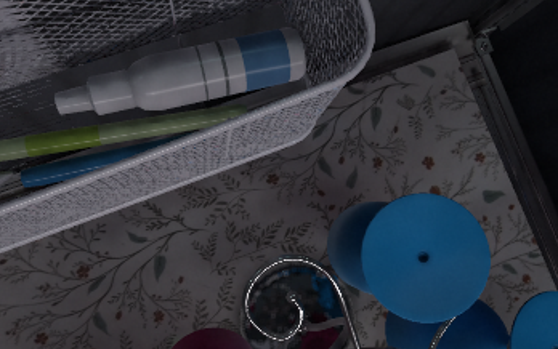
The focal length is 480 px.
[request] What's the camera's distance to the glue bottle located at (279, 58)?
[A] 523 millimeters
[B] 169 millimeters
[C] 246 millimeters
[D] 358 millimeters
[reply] C
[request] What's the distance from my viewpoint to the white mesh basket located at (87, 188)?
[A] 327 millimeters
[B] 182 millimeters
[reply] B
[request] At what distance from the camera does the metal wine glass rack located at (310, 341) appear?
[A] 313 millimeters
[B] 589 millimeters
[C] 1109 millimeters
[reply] B
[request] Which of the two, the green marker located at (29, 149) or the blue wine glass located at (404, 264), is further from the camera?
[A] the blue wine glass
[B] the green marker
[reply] A
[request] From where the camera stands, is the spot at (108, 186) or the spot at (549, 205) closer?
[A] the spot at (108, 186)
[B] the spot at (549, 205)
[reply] A
